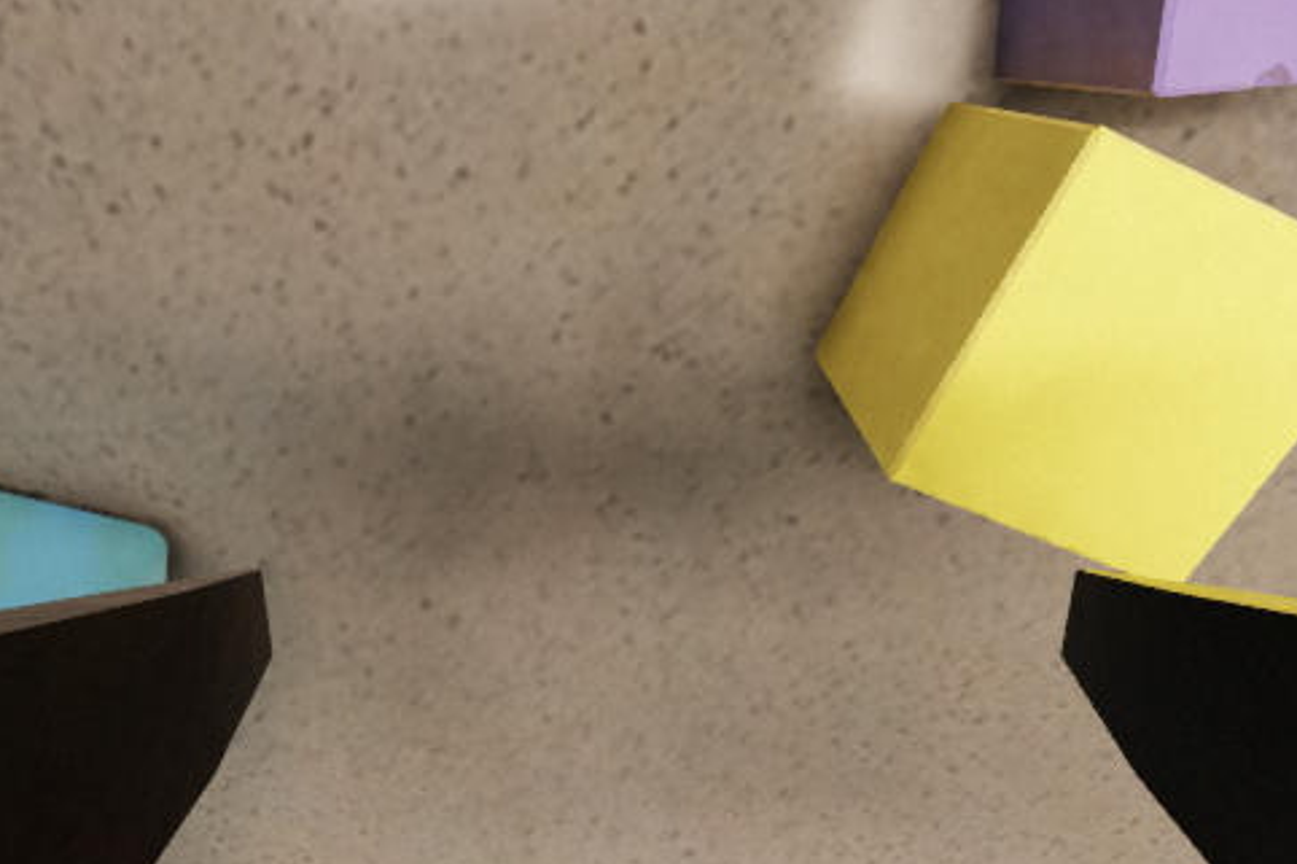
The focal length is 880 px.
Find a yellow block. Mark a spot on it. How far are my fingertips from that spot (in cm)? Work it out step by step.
Where the fingertips would meet: pixel (667, 597), depth ≈ 9.1 cm
Yellow block: pixel (1174, 297), depth ≈ 12.4 cm
Ahead = object depth - fingertip depth = 12.4 - 9.1 = 3.3 cm
Right of the fingertips ≈ 7.4 cm
Down from the fingertips ≈ -3.6 cm
Distance = √(ahead² + right² + down²) = √(3.3² + 7.4² + (-3.6)²) = 8.9 cm
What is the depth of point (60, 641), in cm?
6.0
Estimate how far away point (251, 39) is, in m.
0.167
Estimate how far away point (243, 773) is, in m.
0.242
